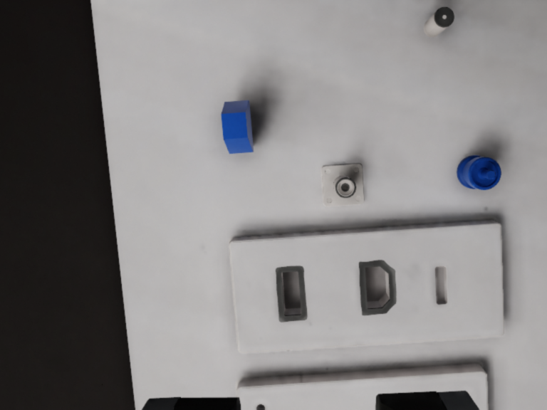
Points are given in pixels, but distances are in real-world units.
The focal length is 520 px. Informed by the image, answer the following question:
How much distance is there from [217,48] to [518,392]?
0.204 m

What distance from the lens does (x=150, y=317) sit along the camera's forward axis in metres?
0.238

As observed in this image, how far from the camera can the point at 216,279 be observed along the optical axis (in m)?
0.235

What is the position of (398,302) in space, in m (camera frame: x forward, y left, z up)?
(0.223, -0.054, -0.042)

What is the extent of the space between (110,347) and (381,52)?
18.1cm

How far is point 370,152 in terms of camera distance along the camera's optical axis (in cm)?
22.5

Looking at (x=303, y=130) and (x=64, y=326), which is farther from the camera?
(x=64, y=326)

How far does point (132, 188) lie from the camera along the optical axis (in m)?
0.232

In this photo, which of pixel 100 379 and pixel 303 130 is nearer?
pixel 303 130

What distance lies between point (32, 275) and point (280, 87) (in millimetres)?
142

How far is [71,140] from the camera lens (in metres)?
0.238

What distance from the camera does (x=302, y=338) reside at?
0.745 ft

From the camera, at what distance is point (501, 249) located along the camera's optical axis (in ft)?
0.715

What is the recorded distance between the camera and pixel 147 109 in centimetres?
22.8

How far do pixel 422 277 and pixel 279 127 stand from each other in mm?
89

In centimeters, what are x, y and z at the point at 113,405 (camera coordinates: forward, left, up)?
(25.1, 7.5, -9.4)

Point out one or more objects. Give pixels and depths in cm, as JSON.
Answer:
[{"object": "small blue block", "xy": [238, 109], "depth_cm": 20.3}]
